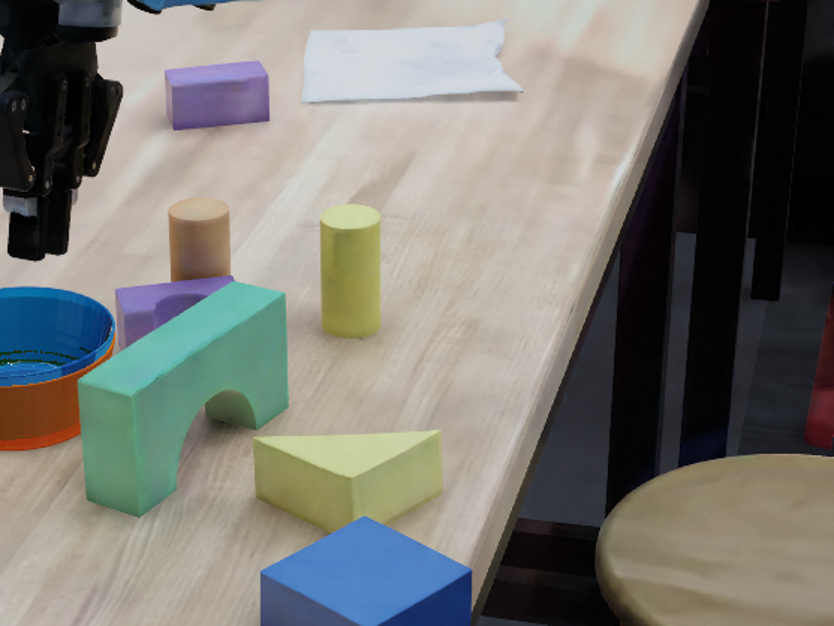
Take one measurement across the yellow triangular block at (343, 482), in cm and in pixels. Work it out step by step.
Physical size ≈ 10.4 cm
Opposite edges: (254, 486), (442, 479)
Size in the image = √((442 − 254)² + (486 − 479)²) = 188 px
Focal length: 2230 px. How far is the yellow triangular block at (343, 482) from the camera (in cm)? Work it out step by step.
Distance = focal length × physical size / size in the image = 2230 × 10.4 / 188 = 123.4 cm
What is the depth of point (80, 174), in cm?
129.2
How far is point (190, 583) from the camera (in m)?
1.164
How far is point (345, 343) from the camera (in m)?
1.405
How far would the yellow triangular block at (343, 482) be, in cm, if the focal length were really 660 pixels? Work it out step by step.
Distance = focal length × physical size / size in the image = 660 × 10.4 / 188 = 36.5 cm
